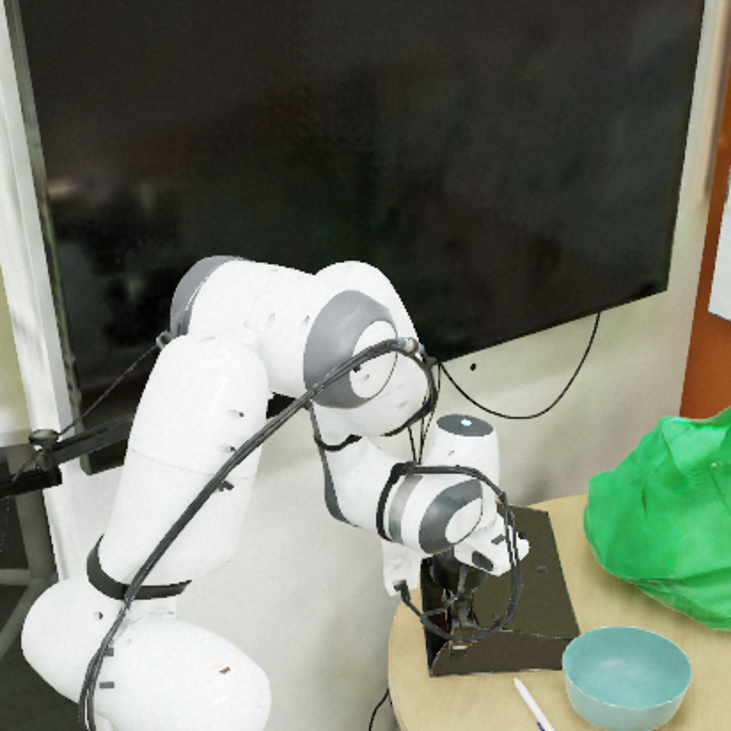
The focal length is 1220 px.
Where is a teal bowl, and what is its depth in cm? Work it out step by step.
Pixel: (614, 683)
Edges: (564, 680), (691, 680)
Size in the image = 691 − 564 = 127 px
True size ≈ 17.1 cm
Depth = focal length × true size / size in the image = 1220 × 17.1 / 127 = 164.3 cm
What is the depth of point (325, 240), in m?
1.672
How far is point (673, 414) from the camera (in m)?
2.515
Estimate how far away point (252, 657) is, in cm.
208.9
